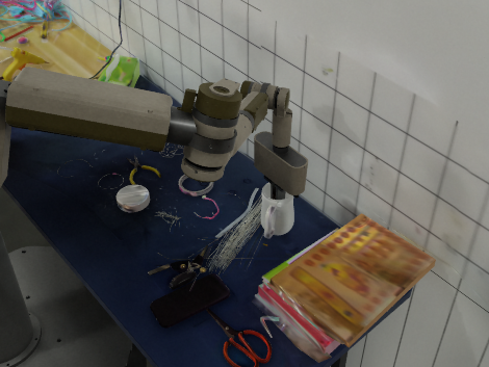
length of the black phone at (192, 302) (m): 0.16
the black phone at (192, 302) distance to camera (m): 1.30
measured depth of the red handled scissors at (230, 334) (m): 1.26
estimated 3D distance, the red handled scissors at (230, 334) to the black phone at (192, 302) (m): 0.11
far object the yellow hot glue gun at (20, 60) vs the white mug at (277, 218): yellow hot glue gun
